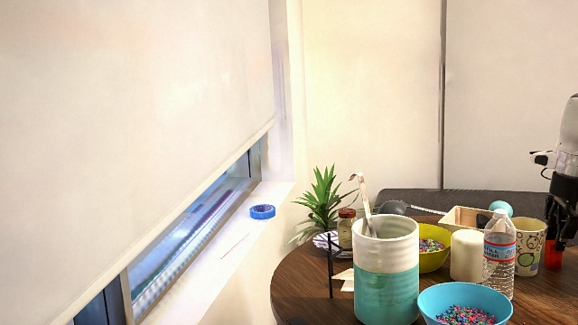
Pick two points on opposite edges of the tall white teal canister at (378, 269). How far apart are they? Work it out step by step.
Actual span ≈ 12.7 cm
Edges: (353, 269), (418, 269)
Span in the image = 418 - 353 = 65 px
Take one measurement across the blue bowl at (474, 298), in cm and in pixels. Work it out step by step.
Actual span ≈ 17.5 cm
Edges: (417, 303), (512, 303)
Span in the image = 512 - 417 = 95 px
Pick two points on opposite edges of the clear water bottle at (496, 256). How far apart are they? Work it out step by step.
Actual span ≈ 6.1 cm
Edges: (483, 256), (514, 258)
Span in the image = sqrt((514 - 483)^2 + (258 - 256)^2) = 31 px
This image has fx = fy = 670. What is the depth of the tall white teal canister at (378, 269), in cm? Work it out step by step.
Distance = focal length * actual span / span in the image = 670 * 12.7 / 65 = 130.9 cm
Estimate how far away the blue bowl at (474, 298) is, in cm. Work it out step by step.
Distance = focal length * actual span / span in the image = 670 * 17.5 / 95 = 123.4 cm
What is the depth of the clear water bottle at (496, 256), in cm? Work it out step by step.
Distance = focal length * actual span / span in the image = 670 * 6.1 / 31 = 131.8 cm
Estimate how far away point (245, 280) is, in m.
2.137
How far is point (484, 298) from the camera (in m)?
1.309
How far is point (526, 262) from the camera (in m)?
1.472
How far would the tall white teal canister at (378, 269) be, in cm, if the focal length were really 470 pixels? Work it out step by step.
Distance = focal length * actual span / span in the image = 470 * 12.7 / 65 = 91.8 cm
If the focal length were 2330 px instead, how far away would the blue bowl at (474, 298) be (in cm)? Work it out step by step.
Distance = focal length * actual span / span in the image = 2330 * 17.5 / 95 = 429.2 cm
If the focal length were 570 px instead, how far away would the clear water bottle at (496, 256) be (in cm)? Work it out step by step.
Distance = focal length * actual span / span in the image = 570 * 6.1 / 31 = 112.2 cm
